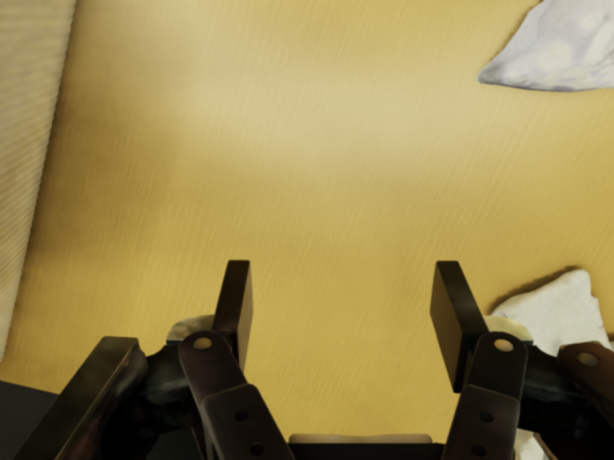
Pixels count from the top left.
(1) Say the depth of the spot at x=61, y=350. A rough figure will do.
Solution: about 47 cm
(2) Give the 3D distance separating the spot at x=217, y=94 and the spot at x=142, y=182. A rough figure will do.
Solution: about 9 cm
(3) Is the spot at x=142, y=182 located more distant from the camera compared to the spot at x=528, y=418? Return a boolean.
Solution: true
